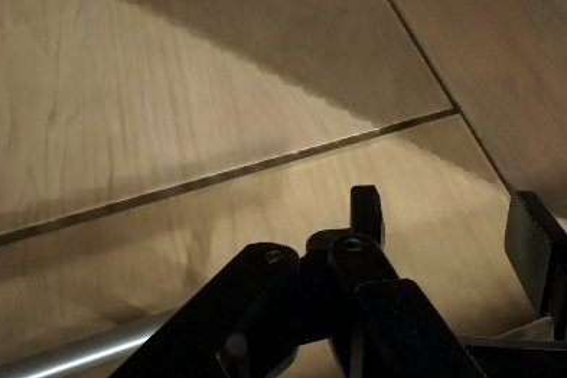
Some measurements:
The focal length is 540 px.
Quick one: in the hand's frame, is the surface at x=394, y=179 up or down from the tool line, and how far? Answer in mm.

down by 28

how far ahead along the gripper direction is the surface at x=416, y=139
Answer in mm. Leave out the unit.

119

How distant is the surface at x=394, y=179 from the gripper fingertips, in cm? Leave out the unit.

10.2

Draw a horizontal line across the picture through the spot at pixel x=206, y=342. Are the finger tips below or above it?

Above.

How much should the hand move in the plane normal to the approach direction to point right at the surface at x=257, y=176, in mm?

left by 76, then down by 26

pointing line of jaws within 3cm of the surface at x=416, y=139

Yes.

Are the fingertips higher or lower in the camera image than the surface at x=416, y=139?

Lower.

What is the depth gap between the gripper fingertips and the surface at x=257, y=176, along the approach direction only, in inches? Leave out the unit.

3.8

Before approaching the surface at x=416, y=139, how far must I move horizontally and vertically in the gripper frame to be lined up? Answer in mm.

right by 7, then down by 12

